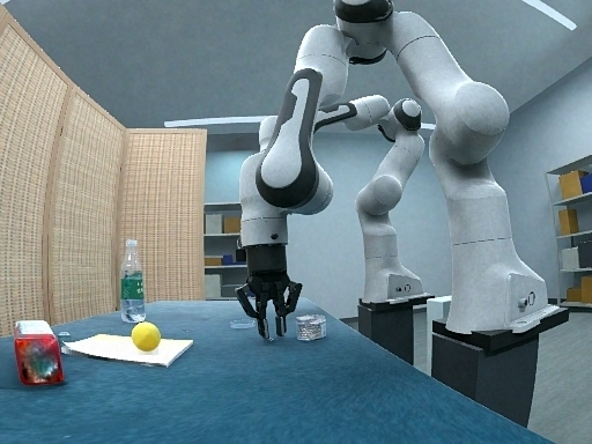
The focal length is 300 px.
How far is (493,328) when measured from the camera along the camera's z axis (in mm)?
349

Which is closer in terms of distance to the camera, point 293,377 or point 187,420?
point 187,420

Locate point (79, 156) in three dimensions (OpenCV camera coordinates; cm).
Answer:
(-98.9, -29.8, 108.1)

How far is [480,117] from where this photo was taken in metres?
0.34

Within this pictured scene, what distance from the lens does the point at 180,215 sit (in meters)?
1.52

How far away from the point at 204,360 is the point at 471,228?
455 mm

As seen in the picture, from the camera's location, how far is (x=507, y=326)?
33.7 cm

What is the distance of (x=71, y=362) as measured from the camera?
0.31 m

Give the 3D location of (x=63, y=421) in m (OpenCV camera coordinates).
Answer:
(-0.204, 0.175, 0.161)

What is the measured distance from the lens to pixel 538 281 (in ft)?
1.23

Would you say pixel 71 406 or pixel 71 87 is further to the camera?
pixel 71 87

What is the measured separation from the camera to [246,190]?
0.54m

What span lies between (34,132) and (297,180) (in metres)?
1.08

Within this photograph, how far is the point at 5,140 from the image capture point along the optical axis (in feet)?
2.04

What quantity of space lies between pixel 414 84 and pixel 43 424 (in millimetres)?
697

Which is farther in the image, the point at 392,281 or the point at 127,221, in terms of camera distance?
the point at 127,221

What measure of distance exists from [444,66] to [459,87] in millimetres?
89
